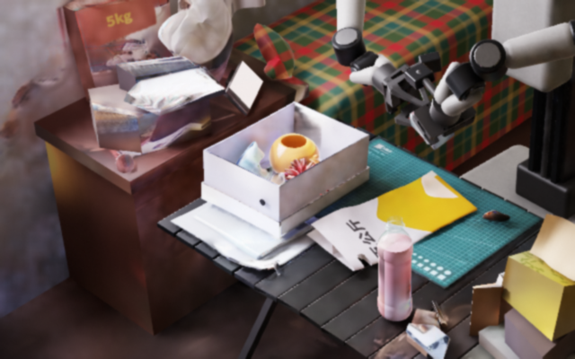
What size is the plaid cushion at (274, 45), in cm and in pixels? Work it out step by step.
Real size ≈ 12.7 cm
Opposite edges: (269, 27), (283, 78)
Size in pixels = √((283 − 269)² + (78 − 27)²) = 53 px
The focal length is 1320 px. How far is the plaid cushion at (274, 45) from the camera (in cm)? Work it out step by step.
Distance = focal length × real size / size in pixels = 1320 × 12.7 / 53 = 316.3 cm
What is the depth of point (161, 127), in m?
2.856
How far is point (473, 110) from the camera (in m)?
2.456
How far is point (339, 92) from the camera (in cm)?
311.2
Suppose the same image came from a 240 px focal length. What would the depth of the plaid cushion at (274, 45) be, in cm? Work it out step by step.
Distance = focal length × real size / size in pixels = 240 × 12.7 / 53 = 57.5 cm
